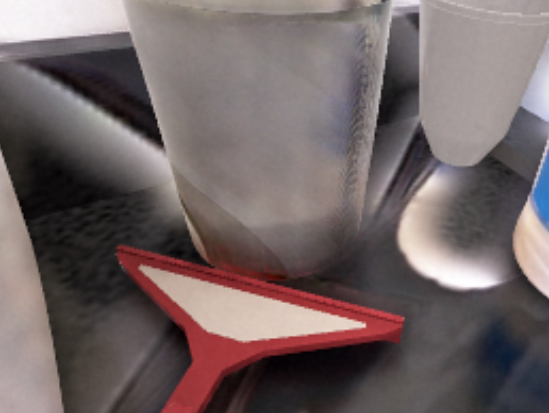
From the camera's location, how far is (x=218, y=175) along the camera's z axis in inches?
7.73

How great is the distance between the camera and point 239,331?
204 mm

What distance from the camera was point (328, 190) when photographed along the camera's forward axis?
20.3 cm

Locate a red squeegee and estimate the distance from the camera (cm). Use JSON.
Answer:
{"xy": [279, 324], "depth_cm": 20.3}

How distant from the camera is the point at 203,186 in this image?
20.7 cm

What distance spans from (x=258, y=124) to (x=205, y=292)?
0.09 metres

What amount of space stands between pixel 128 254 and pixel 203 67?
0.12 m

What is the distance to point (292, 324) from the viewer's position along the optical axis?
0.20m

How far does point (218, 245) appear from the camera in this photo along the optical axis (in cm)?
23.2

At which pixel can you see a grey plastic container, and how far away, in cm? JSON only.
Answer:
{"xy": [471, 60], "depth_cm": 23.3}

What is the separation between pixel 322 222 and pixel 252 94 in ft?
0.26

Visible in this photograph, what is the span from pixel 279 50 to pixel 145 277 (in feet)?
0.43

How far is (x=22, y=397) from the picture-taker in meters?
0.16

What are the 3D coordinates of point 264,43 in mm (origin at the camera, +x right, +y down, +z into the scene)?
(-1, -56, 149)

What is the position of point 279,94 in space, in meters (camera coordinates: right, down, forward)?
(0.004, -0.042, 0.163)

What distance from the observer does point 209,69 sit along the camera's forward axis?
16.0 centimetres
